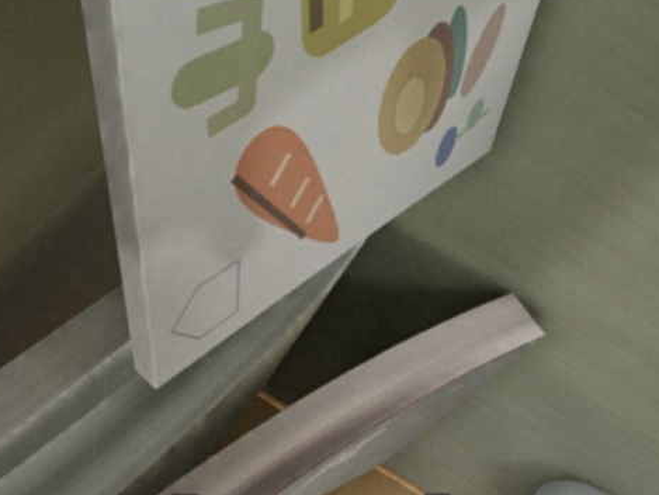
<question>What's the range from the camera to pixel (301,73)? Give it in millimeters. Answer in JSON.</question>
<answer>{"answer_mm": 163}</answer>
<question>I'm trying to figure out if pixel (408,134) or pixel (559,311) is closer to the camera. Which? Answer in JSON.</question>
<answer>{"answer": "pixel (408,134)"}</answer>
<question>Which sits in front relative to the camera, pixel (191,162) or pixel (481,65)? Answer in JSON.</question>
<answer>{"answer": "pixel (191,162)"}</answer>
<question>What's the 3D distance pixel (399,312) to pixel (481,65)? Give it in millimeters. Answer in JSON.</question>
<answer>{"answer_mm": 156}</answer>
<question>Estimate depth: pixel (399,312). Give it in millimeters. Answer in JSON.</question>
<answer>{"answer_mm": 358}</answer>
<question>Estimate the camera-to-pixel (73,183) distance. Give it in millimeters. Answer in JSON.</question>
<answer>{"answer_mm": 261}</answer>
